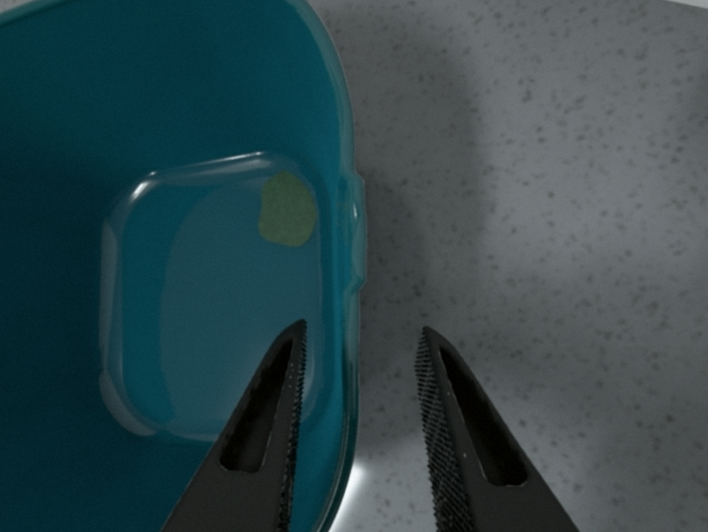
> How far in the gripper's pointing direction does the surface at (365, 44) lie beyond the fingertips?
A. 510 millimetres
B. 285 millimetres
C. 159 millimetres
C.
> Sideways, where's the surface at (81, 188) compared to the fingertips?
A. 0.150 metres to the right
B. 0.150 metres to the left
B.
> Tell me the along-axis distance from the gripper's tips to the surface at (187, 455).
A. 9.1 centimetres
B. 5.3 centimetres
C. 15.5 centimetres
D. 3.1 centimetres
D.
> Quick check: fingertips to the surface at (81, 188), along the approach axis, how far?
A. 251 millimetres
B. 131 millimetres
B.
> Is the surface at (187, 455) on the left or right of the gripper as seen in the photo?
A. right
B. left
B.
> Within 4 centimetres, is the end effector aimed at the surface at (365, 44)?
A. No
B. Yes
A.
